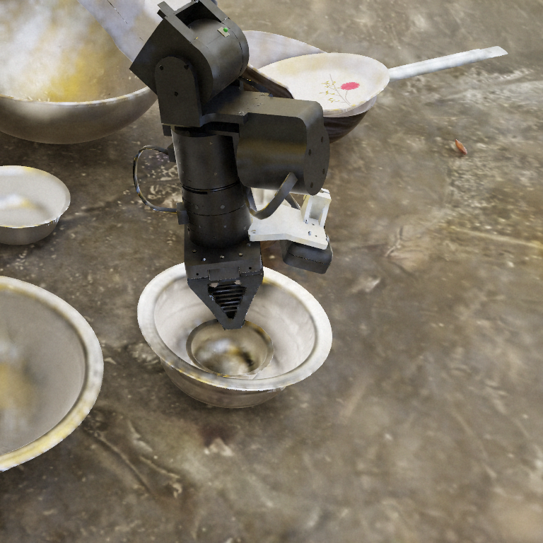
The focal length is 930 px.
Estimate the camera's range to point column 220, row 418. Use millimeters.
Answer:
About 821 mm from the camera.
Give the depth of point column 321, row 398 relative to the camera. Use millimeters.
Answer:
Maybe 864 mm.
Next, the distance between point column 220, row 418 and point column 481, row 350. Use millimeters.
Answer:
About 302 mm apart.
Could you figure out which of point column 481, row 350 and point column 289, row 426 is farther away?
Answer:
Point column 481, row 350 is further.
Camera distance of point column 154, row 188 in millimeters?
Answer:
Its depth is about 1085 mm.
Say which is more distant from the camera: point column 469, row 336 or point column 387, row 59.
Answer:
Probably point column 387, row 59.
